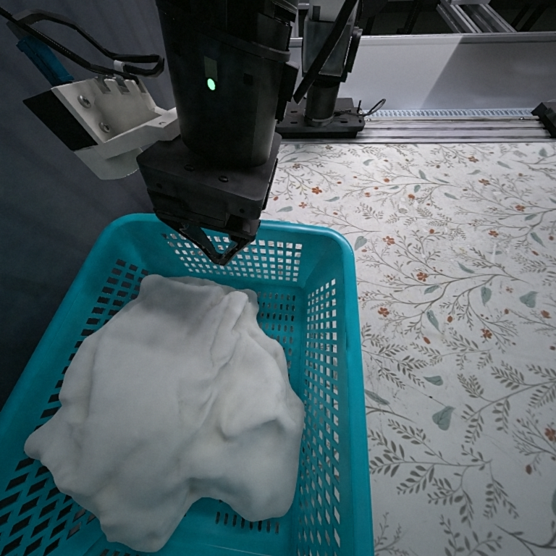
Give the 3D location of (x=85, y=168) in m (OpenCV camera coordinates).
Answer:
(-0.230, -0.131, 0.199)

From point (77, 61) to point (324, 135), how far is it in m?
0.422

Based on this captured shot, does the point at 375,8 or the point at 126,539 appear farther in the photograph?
the point at 375,8

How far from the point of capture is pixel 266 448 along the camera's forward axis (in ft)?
0.513

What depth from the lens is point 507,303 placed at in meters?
0.247

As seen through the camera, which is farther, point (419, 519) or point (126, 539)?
point (419, 519)

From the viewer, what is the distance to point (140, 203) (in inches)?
11.06

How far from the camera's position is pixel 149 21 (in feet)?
0.938

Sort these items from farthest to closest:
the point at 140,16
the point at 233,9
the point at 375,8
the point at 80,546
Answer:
the point at 375,8
the point at 140,16
the point at 80,546
the point at 233,9

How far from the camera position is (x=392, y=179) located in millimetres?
336

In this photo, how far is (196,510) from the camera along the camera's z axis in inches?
6.94

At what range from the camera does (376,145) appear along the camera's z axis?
0.371 metres

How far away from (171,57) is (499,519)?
452 millimetres

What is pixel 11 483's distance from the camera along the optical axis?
15.8cm

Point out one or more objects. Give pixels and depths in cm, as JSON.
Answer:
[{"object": "teal plastic basket", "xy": [323, 266], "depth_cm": 19.5}]

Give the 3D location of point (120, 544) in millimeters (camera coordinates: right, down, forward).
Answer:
(-153, 259, 162)

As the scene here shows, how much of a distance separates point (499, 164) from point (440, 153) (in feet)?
0.371

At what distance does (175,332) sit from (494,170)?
0.632 metres
